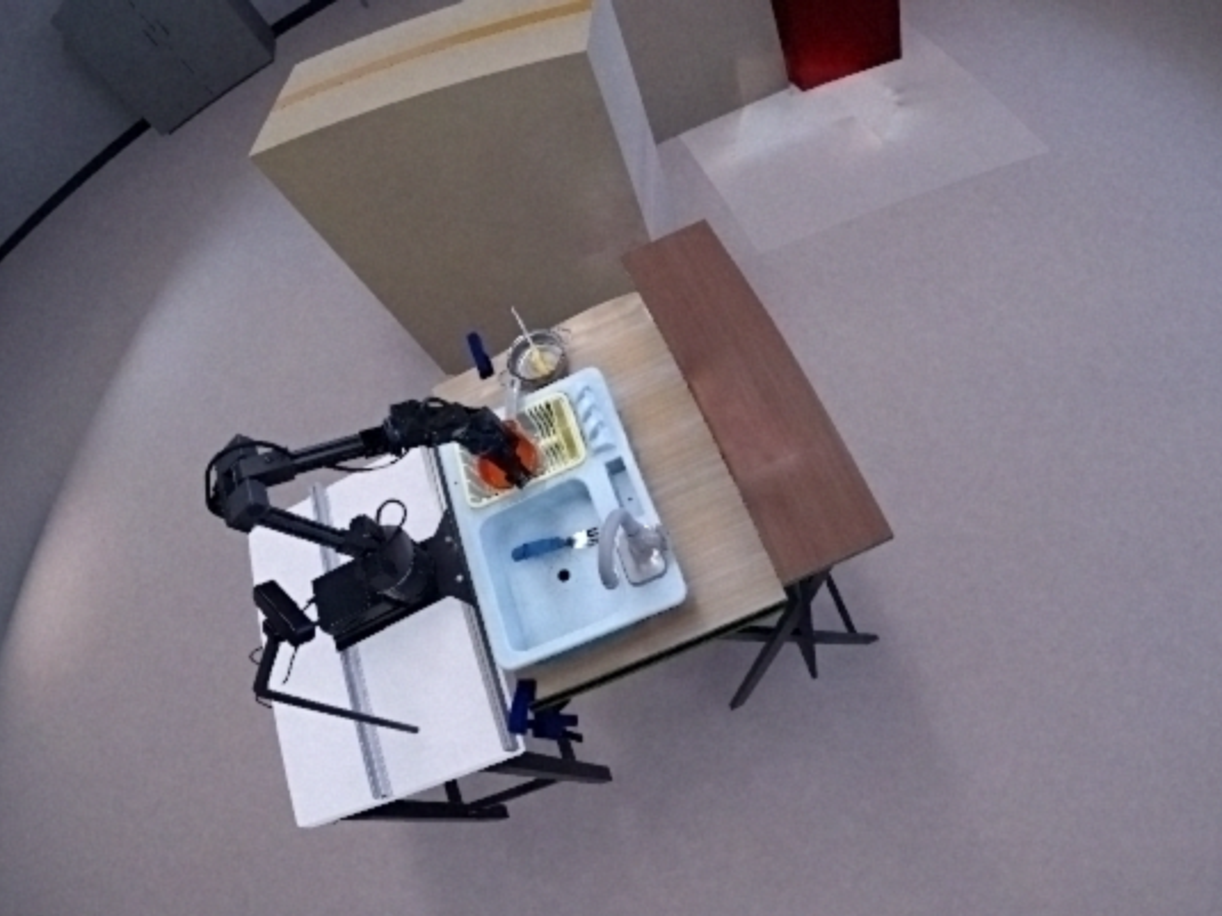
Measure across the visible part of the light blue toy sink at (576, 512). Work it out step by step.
True size ≈ 26.7 cm
Edges: (468, 560), (643, 483)
Size in pixels = √((643 − 468)² + (560 − 483)²) = 191 px
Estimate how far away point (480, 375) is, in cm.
124.1
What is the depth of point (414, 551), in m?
1.042
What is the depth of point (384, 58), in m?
1.345
